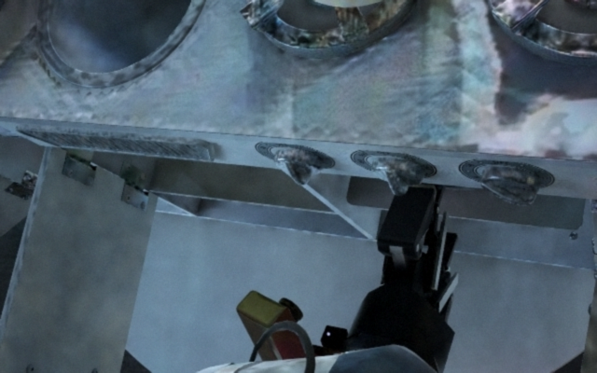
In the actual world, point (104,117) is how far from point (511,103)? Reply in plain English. Measured in 3D, the distance from point (104,117) to point (511,103) is 12 in.
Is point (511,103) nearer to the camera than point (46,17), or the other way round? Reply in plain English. Of point (46,17) and point (511,103), the one in front from the camera's view is point (511,103).
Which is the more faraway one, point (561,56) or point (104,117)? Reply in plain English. Seen from the camera, of point (561,56) and point (104,117) the further one is point (104,117).
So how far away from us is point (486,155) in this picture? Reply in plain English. The estimated depth of point (486,155) from the camera is 16 in.
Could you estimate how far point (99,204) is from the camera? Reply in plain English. Point (99,204) sits 29 in from the camera.
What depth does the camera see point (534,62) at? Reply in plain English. Measured from the camera, point (534,62) is 16 in away.
